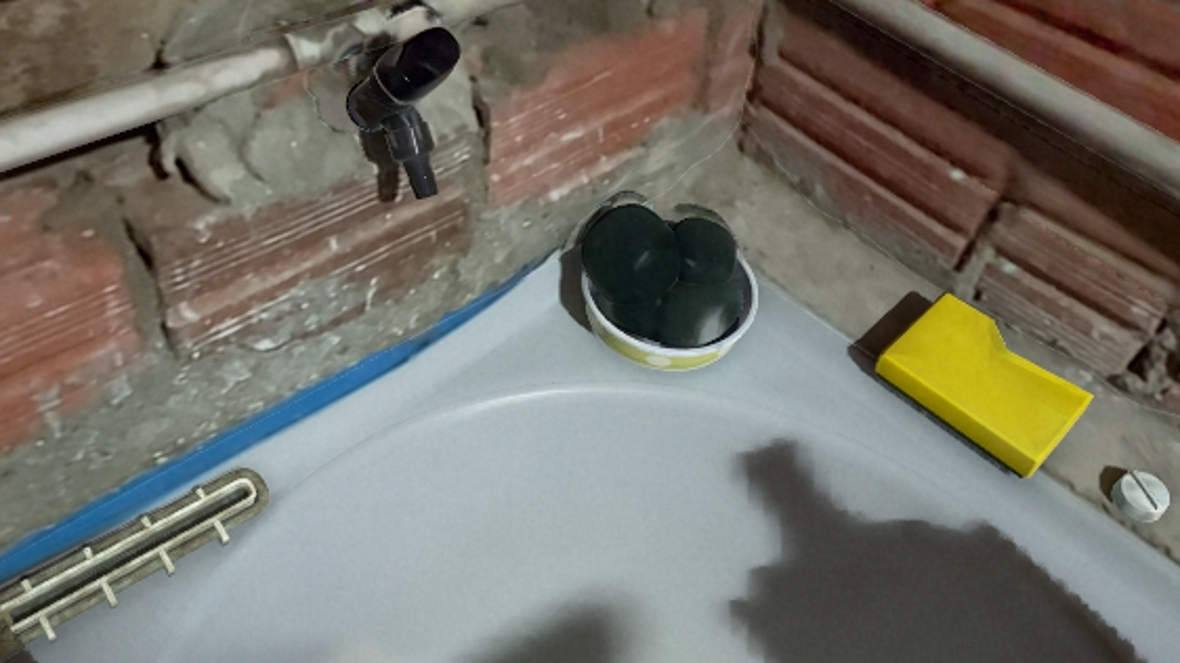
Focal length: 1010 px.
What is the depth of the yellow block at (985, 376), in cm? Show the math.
Physical size: about 6.1 cm
Endpoints: (949, 427), (1006, 348)
Apparent size = sqrt((1006 - 949)^2 + (427 - 348)^2) = 97 px
Depth = focal length * physical size / apparent size = 1010 * 6.1 / 97 = 63.5 cm
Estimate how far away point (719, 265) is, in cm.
66.1
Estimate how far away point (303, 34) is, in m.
0.491
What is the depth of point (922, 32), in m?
0.570
